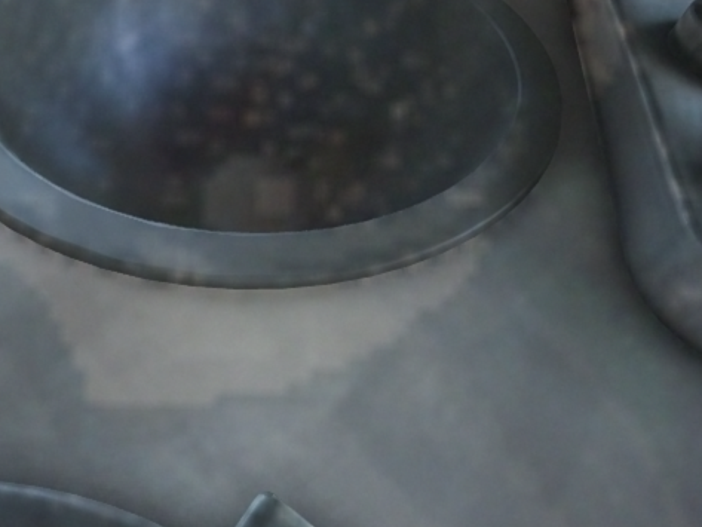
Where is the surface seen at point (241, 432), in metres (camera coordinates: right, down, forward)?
(-0.017, 0.025, 0.071)

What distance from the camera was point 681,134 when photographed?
0.104m

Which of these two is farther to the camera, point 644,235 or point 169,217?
point 169,217

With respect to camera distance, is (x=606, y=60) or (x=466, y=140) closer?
(x=606, y=60)

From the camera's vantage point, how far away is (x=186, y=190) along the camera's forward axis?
17.8cm

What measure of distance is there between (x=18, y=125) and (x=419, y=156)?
0.409 feet

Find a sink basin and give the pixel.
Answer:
[315, 66]

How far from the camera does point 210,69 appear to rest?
0.635 ft

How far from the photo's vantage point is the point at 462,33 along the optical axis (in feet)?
0.544

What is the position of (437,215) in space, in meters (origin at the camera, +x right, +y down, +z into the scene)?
(0.016, -0.010, 0.100)

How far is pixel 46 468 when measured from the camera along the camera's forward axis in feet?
0.208

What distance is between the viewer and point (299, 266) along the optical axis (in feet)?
0.287

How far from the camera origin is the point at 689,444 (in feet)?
0.267

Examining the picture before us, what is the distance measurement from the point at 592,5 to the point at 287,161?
0.372ft

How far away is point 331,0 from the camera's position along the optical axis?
0.624 ft

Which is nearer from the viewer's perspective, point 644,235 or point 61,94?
point 644,235

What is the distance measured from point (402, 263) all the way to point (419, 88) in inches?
4.41

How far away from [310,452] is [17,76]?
134 mm
